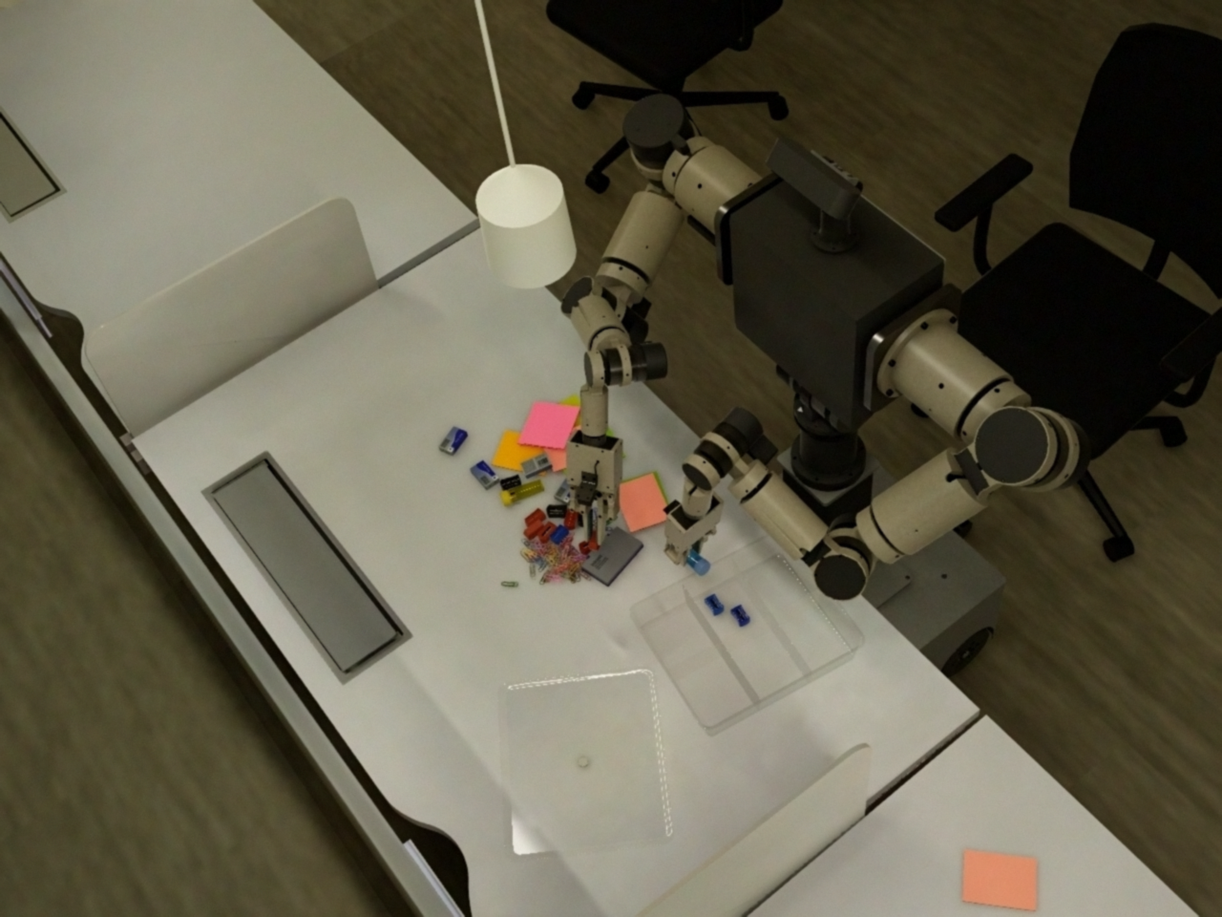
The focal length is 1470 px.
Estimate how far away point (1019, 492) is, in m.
3.421
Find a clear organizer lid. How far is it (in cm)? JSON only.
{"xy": [596, 777], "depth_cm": 226.9}
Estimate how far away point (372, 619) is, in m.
2.471
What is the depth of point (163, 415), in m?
2.765
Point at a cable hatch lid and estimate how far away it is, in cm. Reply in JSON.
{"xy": [363, 633], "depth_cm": 245.7}
